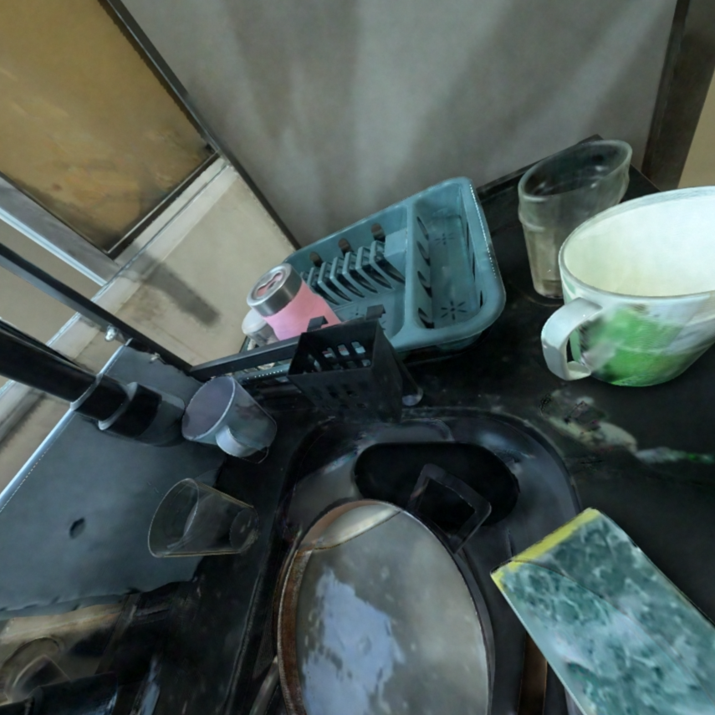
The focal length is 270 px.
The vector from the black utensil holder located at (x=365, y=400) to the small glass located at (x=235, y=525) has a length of 0.203 m.
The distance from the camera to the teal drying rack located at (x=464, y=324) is 0.266 m.
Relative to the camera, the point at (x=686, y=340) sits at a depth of 0.176 m.
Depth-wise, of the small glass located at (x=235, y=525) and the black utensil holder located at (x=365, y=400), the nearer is the black utensil holder.
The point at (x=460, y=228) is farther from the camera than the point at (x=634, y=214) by 0.243 m.
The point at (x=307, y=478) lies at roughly 0.365 m from the camera.
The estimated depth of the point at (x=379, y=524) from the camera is 0.293 m.
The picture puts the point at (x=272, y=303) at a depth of 0.300 m.
